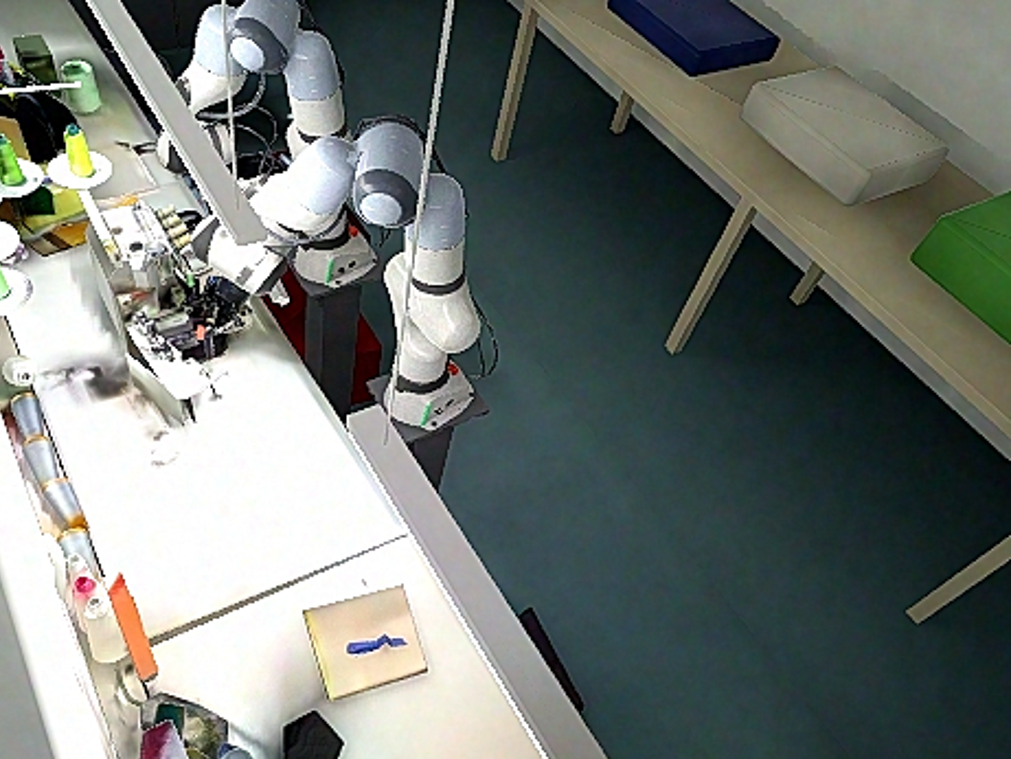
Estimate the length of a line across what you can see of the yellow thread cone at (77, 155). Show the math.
Physical size ~ 11.6 cm
Edges: (68, 126), (84, 175)
Size in the image = sqrt((84 - 68)**2 + (175 - 126)**2) = 52 px
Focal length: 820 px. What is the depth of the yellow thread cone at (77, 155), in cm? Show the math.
Depth = focal length * physical size / size in the image = 820 * 11.6 / 52 = 182.9 cm
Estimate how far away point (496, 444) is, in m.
2.938
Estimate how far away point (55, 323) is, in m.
1.924
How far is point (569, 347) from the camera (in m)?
3.285
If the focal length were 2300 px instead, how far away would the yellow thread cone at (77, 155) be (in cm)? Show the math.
Depth = focal length * physical size / size in the image = 2300 * 11.6 / 52 = 513.1 cm
